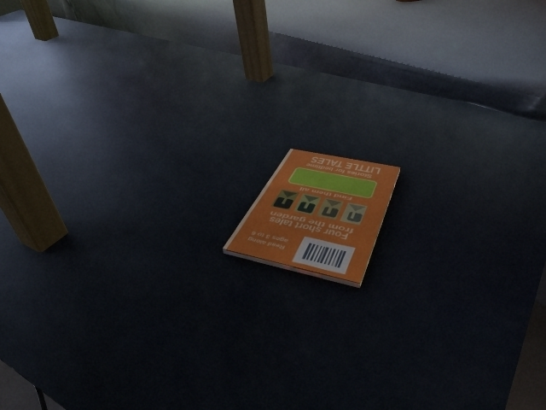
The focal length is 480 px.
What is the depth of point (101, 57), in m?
0.897
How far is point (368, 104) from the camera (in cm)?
70.4
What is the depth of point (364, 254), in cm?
45.7
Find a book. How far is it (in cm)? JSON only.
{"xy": [320, 199], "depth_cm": 52.5}
